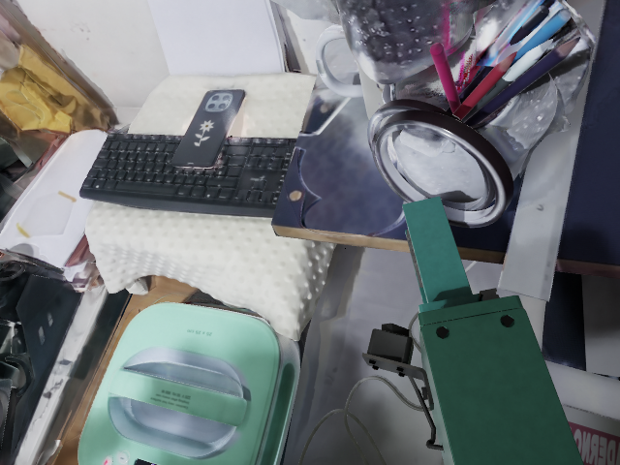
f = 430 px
The z-distance from the camera to the black phone at (x=219, y=104) is 72 cm.
The vector from the dark brown tape roll at (x=469, y=140) to the black phone at (x=219, y=104) has a length of 58 cm.
In this image, the dark brown tape roll at (x=469, y=140) is behind point (x=476, y=331) by roughly 4 cm.
Between point (x=511, y=202) and point (x=417, y=158), the one lying at greater depth is point (x=511, y=202).
The segment joining point (x=531, y=285) and point (x=550, y=408) has a length of 15 cm.
Point (x=189, y=220) sits 65 cm from the camera.
From the lens, point (x=550, y=408) is about 16 cm away.
Relative to the camera, point (x=612, y=228) sits at a depth of 30 cm.
